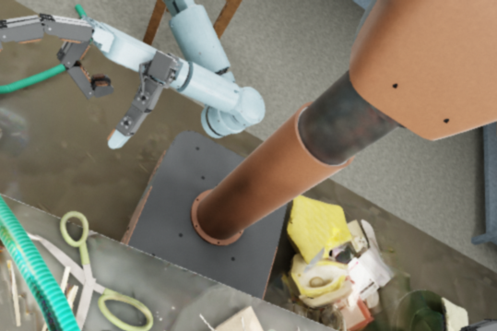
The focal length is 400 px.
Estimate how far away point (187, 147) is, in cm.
136.0
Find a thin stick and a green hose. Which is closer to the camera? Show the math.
Thin stick: at (13, 285), depth ≈ 54.0 cm
Green hose: at (20, 250), depth ≈ 43.4 cm
Compare the depths: 43.4 < 54.0
Answer: green hose
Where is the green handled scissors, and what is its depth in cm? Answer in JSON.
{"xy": [87, 278], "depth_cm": 58.0}
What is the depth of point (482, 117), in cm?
57.7
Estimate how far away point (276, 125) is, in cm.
194.9
